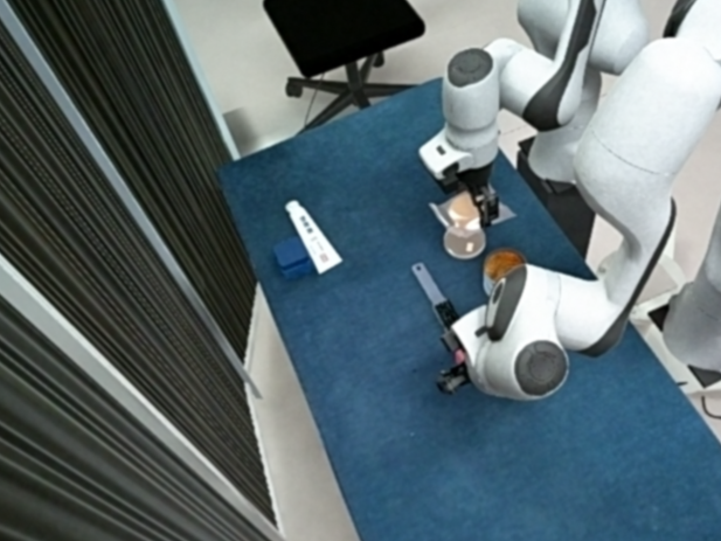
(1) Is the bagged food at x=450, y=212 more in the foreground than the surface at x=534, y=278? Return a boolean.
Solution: False
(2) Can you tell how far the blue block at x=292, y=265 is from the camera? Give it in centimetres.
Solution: Roughly 137 centimetres from the viewpoint.
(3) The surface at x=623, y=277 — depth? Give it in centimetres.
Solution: The camera is 82 centimetres from the surface at x=623, y=277.
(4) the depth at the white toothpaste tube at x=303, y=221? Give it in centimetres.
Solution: The camera is 145 centimetres from the white toothpaste tube at x=303, y=221.
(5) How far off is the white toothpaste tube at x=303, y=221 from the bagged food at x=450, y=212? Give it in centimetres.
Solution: I get 34 centimetres.
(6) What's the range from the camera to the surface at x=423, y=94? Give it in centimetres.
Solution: Looks like 166 centimetres.
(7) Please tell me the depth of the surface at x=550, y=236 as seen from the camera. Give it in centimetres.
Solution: Its depth is about 137 centimetres.
